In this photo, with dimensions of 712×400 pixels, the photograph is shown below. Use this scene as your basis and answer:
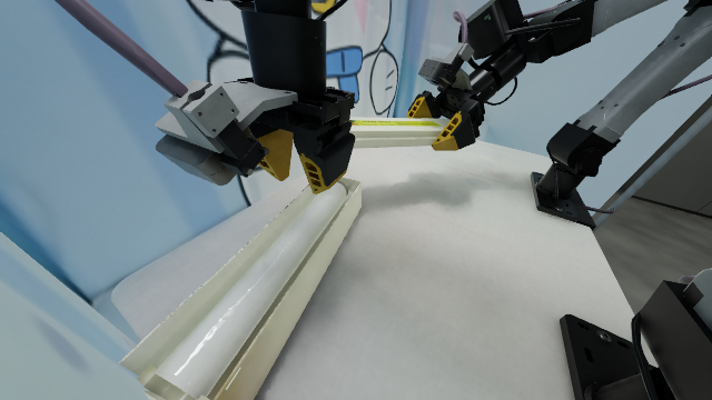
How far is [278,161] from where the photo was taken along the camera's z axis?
225mm

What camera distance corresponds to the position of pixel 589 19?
30.3 centimetres

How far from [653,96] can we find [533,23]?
0.797 feet

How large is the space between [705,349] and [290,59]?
0.951 ft

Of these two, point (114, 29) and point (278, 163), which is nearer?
point (114, 29)

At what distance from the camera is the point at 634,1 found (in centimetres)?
29.5

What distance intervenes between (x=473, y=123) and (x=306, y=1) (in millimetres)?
303

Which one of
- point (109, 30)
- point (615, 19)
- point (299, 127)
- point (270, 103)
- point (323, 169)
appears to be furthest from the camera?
point (615, 19)

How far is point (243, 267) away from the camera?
0.833 ft

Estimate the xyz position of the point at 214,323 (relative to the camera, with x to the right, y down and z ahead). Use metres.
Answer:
(-0.119, 0.104, 0.177)

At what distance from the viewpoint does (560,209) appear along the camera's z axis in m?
0.435

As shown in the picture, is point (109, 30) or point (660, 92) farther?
point (660, 92)

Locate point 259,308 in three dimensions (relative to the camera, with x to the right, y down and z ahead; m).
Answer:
(-0.092, 0.104, 0.202)

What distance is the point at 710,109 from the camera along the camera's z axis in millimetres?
580

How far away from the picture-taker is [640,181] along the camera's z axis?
0.709 metres

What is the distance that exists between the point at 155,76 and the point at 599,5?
0.522 meters

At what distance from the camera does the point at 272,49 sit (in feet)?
0.449
